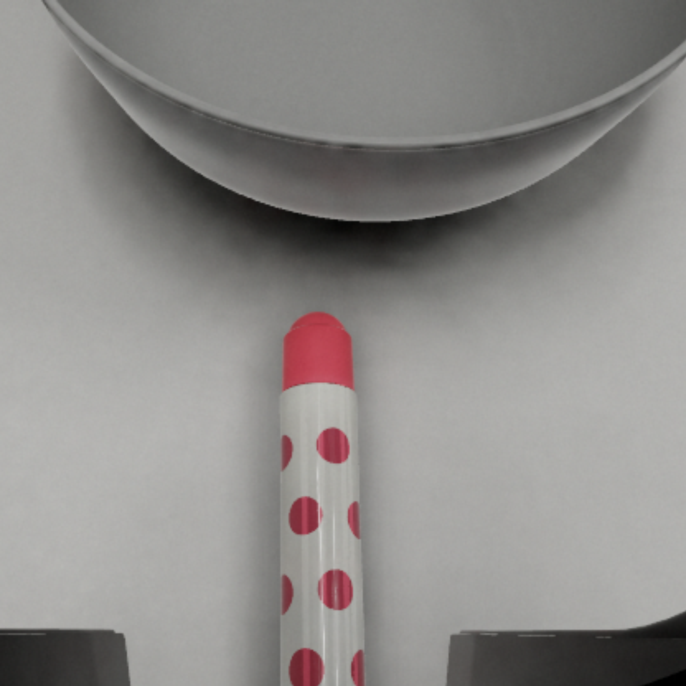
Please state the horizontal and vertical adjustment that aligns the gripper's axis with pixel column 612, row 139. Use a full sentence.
It's 8.9 cm right and 4.1 cm up in the gripper's frame.

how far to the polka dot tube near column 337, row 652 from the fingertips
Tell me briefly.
Roughly 5.7 cm.

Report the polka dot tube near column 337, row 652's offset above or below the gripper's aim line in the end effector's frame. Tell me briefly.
You'd move 3.8 cm down.

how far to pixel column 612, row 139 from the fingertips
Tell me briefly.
Roughly 18.7 cm.

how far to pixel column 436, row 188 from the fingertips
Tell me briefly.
Roughly 10.3 cm.

